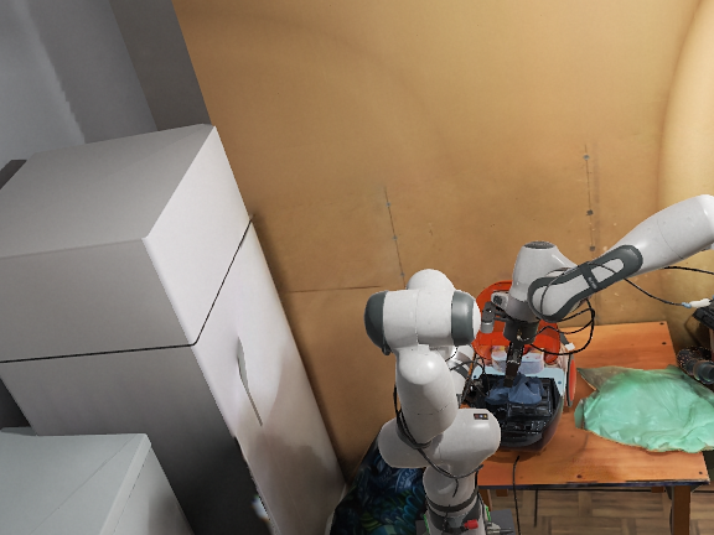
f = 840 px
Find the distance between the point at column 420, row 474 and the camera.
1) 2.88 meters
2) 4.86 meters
1
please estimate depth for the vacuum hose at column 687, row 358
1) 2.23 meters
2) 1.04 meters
1
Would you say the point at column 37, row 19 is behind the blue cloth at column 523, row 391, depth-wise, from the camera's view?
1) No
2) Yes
2
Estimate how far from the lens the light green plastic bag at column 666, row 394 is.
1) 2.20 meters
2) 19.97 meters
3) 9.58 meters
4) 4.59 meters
1
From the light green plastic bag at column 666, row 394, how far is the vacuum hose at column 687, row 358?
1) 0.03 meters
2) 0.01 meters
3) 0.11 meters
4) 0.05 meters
3
